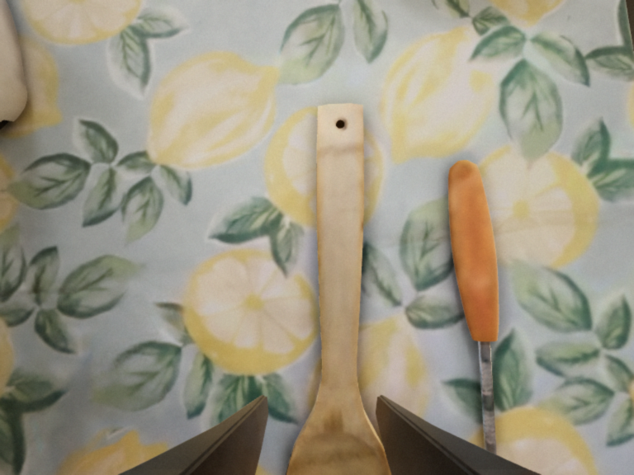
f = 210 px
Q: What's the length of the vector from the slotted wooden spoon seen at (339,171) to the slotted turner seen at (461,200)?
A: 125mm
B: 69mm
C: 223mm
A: B: 69mm
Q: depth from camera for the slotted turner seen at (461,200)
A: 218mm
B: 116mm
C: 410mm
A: B: 116mm
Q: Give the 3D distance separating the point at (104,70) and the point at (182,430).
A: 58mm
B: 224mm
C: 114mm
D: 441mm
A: B: 224mm
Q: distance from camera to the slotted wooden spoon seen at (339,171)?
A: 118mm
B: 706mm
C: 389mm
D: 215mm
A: A: 118mm
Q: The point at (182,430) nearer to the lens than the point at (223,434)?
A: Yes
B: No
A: B: No
